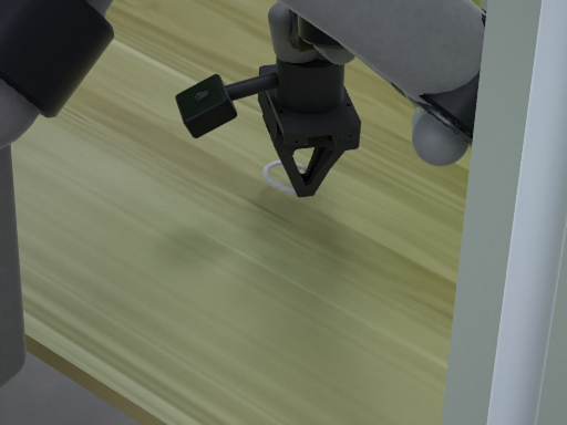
Can you tell if pixel (468, 40) is more than 170 cm away from the camera? Format: JSON
=> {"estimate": false}
Camera-wise, pixel (470, 117) or the white plastic ring at (282, 187), which is closer? Format: JSON
=> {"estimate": "pixel (470, 117)"}
Depth estimate for pixel (422, 27), please. Answer in cm. Format: JSON
=> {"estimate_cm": 108.1}
